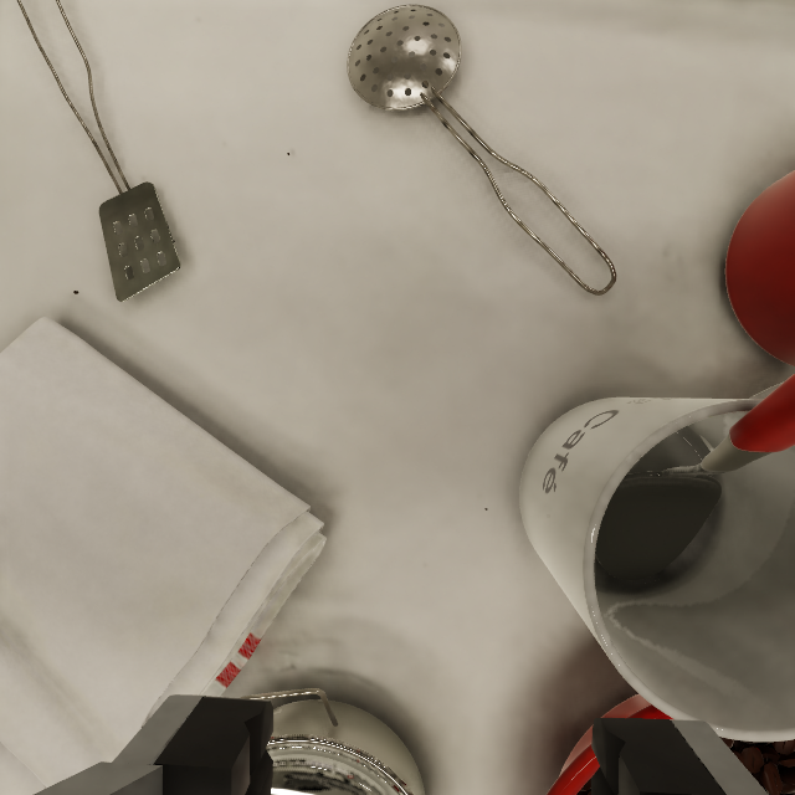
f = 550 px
Query: Would you say the small steel lidded pot near (331, 718) is left or right of the gripper?
Result: left
Query: Operator question: is the steel slotted spatula near (116, 205) to the gripper's left in this view? Answer yes or no.
Result: yes
Query: How far do I shift left or right to line up with the spot at (319, 434) (cm)?
Result: left by 4.6cm
Query: Along the tool's pointing axis, how far past the tip is the steel slotted spatula near (116, 205) (cm)?
Result: 14.3cm
Query: How much lateral travel brings the tool tip in line with the steel skimmer ladle near (416, 76) (cm)?
Result: left by 0.5cm
